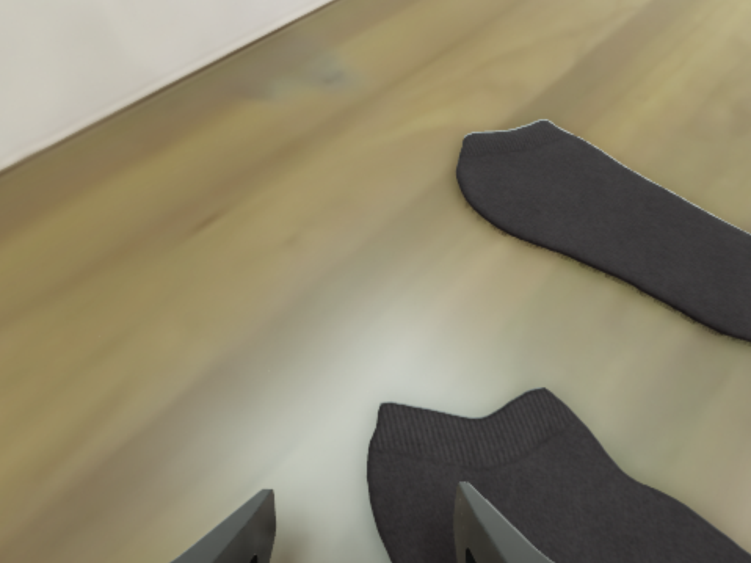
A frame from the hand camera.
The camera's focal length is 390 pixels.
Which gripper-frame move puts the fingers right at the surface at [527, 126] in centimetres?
Shift 8.9 centimeters to the right, 11.2 centimeters up and 17.3 centimeters forward.
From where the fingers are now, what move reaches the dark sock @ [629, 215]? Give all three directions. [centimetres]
Approximately 13.1 centimeters to the right, 6.5 centimeters up and 12.6 centimeters forward.
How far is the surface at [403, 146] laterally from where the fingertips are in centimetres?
Maybe 1.6 centimeters to the right.
